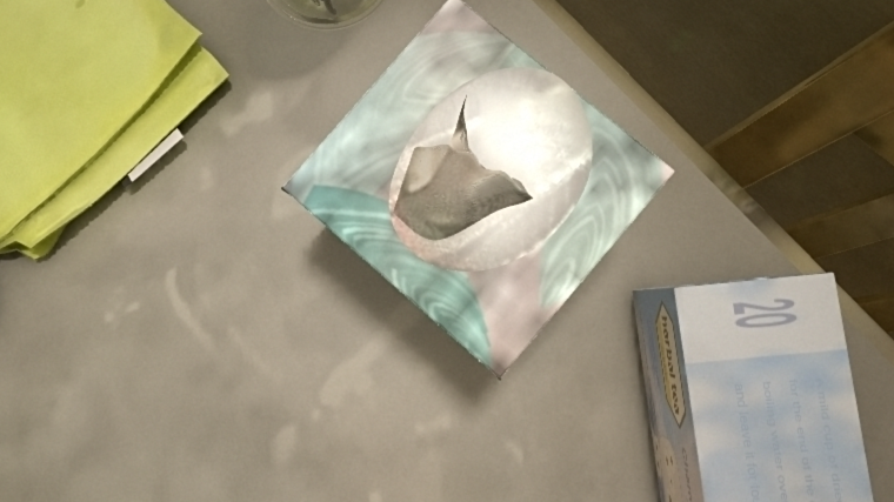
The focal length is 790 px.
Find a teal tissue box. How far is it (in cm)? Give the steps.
Pixel: (469, 218)
Edges: (371, 86), (586, 275)
Size in the image = √((586 - 371)² + (275 - 86)²) = 286 px
Physical size ≈ 11.2 cm
Distance = focal length · physical size / size in the image = 790 · 11.2 / 286 = 30.9 cm
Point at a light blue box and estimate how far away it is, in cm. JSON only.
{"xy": [755, 397], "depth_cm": 33.5}
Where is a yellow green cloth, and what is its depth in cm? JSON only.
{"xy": [18, 15], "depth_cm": 44.2}
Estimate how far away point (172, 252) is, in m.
0.443
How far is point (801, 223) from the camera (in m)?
0.496
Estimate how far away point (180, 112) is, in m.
0.435
